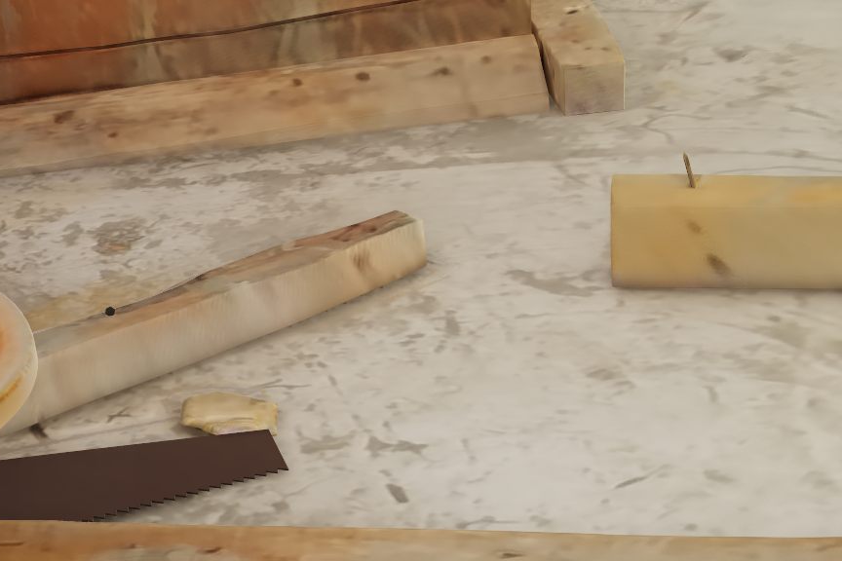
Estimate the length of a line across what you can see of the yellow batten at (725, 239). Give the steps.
Physical span ~ 6.6 cm
Edge pixels: (725, 288), (727, 174)
Apparent span = sqrt((727 - 725)**2 + (288 - 174)**2) = 114 px
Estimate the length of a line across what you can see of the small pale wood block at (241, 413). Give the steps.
Physical span ~ 5.2 cm
Edge pixels: (181, 412), (277, 414)
Apparent span = sqrt((277 - 181)**2 + (414 - 412)**2) = 96 px
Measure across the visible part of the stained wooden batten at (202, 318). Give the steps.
Physical span ~ 4.8 cm
Edge pixels: (187, 278), (217, 354)
Apparent span = sqrt((217 - 187)**2 + (354 - 278)**2) = 82 px
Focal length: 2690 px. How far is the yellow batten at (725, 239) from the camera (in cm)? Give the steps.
Distance = focal length * physical span / apparent span = 2690 * 6.6 / 114 = 155.7 cm
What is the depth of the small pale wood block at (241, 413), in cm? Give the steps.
Distance = focal length * physical span / apparent span = 2690 * 5.2 / 96 = 145.7 cm
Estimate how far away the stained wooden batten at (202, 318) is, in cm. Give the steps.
Distance = focal length * physical span / apparent span = 2690 * 4.8 / 82 = 157.5 cm
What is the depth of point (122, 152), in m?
1.811
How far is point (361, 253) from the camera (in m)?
1.582
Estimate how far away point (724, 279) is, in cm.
156.4
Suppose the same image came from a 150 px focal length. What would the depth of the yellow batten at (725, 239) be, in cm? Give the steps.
Distance = focal length * physical span / apparent span = 150 * 6.6 / 114 = 8.7 cm
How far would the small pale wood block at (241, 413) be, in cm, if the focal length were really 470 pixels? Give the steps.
Distance = focal length * physical span / apparent span = 470 * 5.2 / 96 = 25.5 cm
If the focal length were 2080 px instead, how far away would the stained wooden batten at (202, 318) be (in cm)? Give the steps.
Distance = focal length * physical span / apparent span = 2080 * 4.8 / 82 = 121.8 cm
